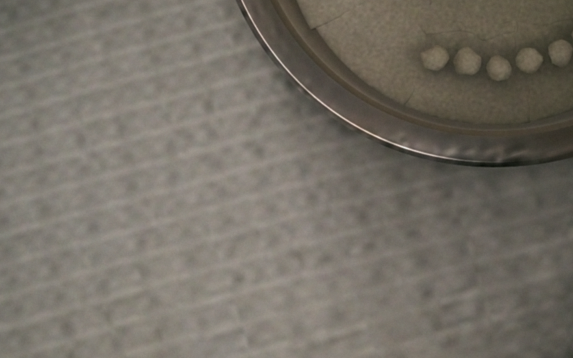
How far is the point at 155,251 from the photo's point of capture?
387 millimetres

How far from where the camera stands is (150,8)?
400mm

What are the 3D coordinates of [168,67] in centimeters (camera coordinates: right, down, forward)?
(-3.1, -3.0, 39.7)

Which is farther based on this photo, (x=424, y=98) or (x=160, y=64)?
(x=160, y=64)

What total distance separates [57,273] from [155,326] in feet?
0.096

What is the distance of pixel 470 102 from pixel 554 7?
3.3 cm

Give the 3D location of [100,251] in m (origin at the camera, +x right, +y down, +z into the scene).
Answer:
(-0.048, 0.019, 0.388)

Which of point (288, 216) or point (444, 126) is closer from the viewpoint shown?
point (444, 126)

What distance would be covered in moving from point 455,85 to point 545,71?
2.3 cm

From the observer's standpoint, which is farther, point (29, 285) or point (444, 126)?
point (29, 285)

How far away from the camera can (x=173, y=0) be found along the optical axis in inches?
15.75

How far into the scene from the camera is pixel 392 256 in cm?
38.3

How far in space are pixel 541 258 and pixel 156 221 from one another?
0.327 ft

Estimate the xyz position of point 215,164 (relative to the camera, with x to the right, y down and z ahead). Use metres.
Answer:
(-0.019, -0.004, 0.391)

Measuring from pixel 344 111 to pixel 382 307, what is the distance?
0.189 feet

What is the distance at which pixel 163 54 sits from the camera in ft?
1.304

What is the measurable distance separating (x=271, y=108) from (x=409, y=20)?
44 millimetres

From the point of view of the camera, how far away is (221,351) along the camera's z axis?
381 mm

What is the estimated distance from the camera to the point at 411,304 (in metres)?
0.380

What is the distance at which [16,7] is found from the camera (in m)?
0.403

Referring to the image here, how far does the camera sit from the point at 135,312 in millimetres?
384
